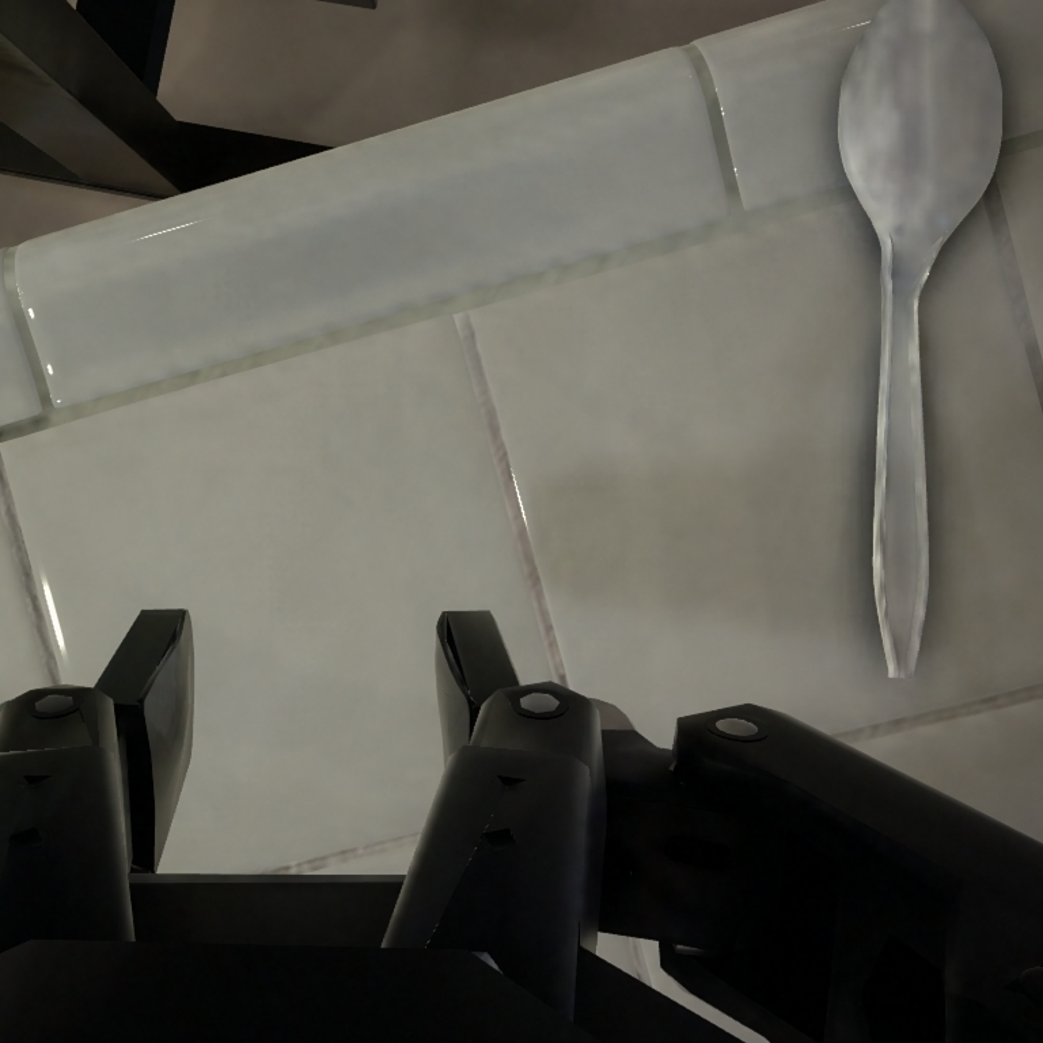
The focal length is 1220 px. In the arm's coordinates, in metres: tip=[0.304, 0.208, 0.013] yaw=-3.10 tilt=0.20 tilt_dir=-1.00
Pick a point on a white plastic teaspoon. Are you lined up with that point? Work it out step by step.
White plastic teaspoon: at (939, 163)
Where the gripper would land: (378, 603)
Error right in the image ≈ 0.112 m
Error up in the image ≈ 0.090 m
Image right, in the arm's axes = (cos(yaw), sin(yaw)) = (cos(-3.10), sin(-3.10)) = (-0.999, -0.042)
Image up, in the arm's axes = (-sin(yaw), cos(yaw)) = (0.042, -0.999)
Move = error right * image right + error up * image up = 0.112 * (-0.999, -0.042) + 0.090 * (0.042, -0.999) = (-0.108, -0.095) m
New position = tip + move = (0.304, 0.208) + (-0.108, -0.095) = (0.196, 0.113) m
Distance to move = sqrt((-0.108)^2 + (-0.095)^2) = 0.144 m
Lined up (within 0.02 m)? 0.144 >= 0.02, so no
